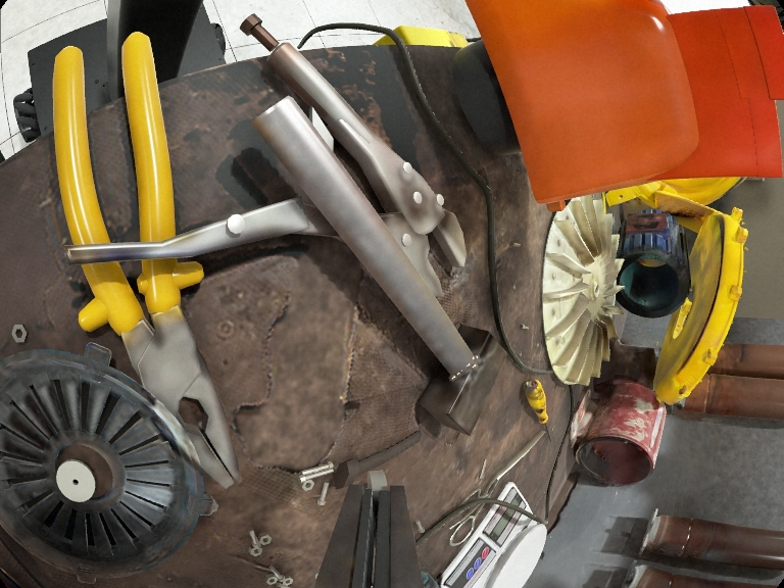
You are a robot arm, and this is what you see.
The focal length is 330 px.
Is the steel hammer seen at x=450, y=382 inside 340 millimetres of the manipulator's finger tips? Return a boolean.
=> true
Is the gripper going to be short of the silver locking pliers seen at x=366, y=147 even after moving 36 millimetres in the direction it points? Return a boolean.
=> true
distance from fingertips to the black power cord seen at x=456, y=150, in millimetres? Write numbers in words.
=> two hundred thirty-four millimetres
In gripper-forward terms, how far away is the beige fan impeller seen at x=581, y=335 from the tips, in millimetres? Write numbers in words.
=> two hundred eighty-three millimetres
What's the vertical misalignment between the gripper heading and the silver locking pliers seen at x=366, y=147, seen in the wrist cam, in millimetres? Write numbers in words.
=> up one hundred forty-two millimetres
